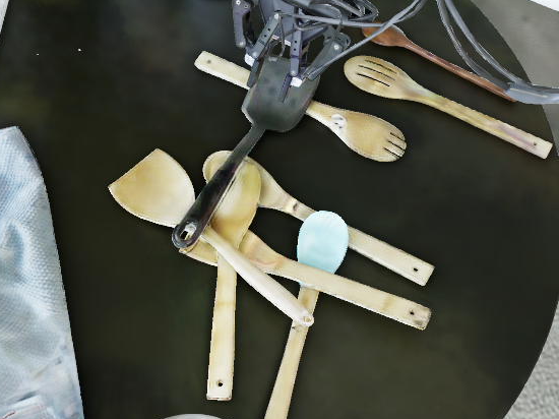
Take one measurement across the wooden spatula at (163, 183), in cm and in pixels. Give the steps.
Actual span ≈ 8.6 cm
Edges: (133, 214), (181, 166)
Span in pixels = √((181 − 133)² + (214 − 166)²) = 68 px
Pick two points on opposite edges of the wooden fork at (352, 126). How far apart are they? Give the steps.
Actual span ≈ 13.7 cm
Edges: (308, 105), (403, 152)
Span in pixels = √((403 − 308)² + (152 − 105)²) = 106 px
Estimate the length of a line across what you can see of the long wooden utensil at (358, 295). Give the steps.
Actual span ≈ 23.2 cm
Edges: (240, 243), (426, 325)
Span in pixels = √((426 − 240)² + (325 − 243)²) = 203 px
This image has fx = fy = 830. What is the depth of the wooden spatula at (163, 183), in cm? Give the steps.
Distance = focal length × actual span ÷ span in pixels = 830 × 8.6 ÷ 68 = 105.0 cm
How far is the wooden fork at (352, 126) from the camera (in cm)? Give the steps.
Distance = focal length × actual span ÷ span in pixels = 830 × 13.7 ÷ 106 = 107.3 cm
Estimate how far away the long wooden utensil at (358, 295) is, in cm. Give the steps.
Distance = focal length × actual span ÷ span in pixels = 830 × 23.2 ÷ 203 = 94.9 cm
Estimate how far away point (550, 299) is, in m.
0.960
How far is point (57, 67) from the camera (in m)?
1.120
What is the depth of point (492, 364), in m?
0.919
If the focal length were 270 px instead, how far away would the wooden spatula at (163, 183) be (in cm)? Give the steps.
Distance = focal length × actual span ÷ span in pixels = 270 × 8.6 ÷ 68 = 34.1 cm
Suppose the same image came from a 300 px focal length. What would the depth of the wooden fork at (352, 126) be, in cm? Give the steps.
Distance = focal length × actual span ÷ span in pixels = 300 × 13.7 ÷ 106 = 38.8 cm
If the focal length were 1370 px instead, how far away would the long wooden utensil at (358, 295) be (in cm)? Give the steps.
Distance = focal length × actual span ÷ span in pixels = 1370 × 23.2 ÷ 203 = 156.6 cm
